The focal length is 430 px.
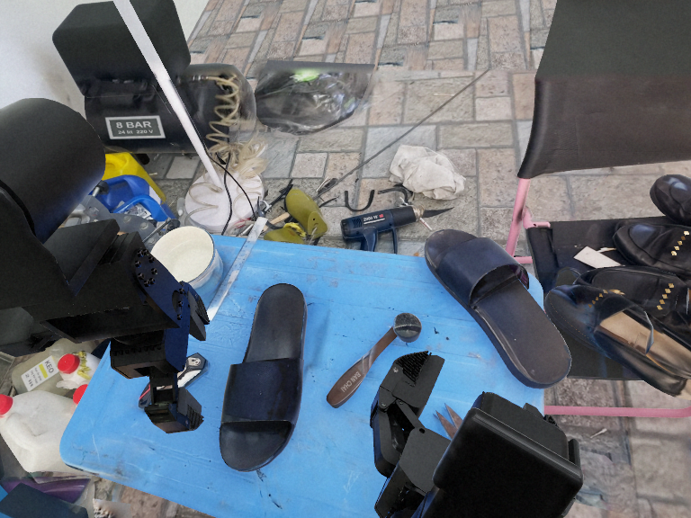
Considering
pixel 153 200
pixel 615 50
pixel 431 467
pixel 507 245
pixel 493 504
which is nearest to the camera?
pixel 493 504

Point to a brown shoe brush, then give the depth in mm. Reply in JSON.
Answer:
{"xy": [338, 394], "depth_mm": 623}

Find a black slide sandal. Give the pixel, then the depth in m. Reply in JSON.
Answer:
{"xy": [485, 281], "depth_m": 0.688}

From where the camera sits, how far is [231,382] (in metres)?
0.588

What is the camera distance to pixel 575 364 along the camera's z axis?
788 mm

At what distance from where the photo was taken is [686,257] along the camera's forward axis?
840 millimetres

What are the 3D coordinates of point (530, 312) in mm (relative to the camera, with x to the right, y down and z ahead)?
(266, 78, 650)

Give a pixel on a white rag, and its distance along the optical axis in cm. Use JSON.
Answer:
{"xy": [444, 183], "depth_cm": 139.5}

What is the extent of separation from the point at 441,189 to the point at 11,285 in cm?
127.9

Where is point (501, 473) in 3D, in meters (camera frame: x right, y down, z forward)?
(0.066, 0.092, 0.191)

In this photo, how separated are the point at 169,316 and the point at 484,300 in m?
0.477

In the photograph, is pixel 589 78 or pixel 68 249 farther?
pixel 589 78

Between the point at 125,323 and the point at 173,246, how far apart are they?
42.1 centimetres

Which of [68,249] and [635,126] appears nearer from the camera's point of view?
[68,249]

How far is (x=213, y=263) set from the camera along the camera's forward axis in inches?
28.17

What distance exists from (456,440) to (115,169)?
1469 millimetres

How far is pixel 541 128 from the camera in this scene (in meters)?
0.859

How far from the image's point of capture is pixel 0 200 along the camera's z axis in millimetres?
208

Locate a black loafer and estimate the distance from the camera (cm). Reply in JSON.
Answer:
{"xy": [568, 305], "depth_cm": 78.4}

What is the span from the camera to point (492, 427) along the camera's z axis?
18.8 centimetres

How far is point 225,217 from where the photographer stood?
1.480 m
